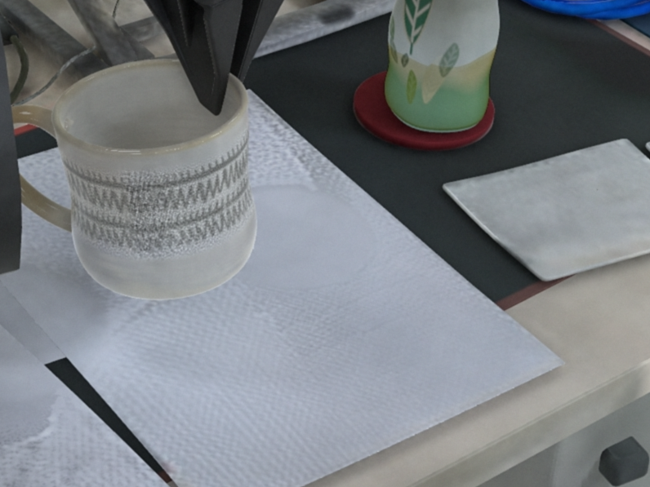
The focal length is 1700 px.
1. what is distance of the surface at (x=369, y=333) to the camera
859 mm
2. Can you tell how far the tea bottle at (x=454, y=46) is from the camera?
964 mm
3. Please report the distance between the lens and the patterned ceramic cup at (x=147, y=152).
745 mm
